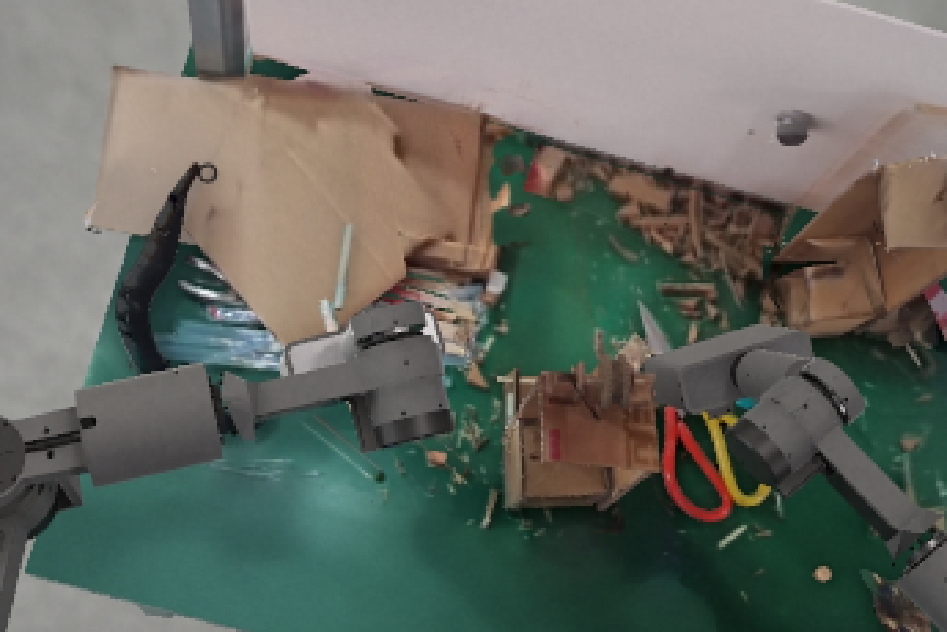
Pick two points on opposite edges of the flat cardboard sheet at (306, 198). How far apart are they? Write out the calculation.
Physical size: about 26.7 cm
Endpoints: (240, 110), (380, 296)
Size in pixels = sqrt((380 - 240)^2 + (296 - 110)^2) = 233 px
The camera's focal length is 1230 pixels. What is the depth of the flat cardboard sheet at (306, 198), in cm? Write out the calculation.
Distance from the camera = focal length * physical size / size in pixels = 1230 * 26.7 / 233 = 140.9 cm
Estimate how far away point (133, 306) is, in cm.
126.5
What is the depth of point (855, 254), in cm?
134.6
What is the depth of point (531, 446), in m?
1.193
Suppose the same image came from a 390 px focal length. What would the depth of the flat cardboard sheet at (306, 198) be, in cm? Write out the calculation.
Distance from the camera = focal length * physical size / size in pixels = 390 * 26.7 / 233 = 44.7 cm
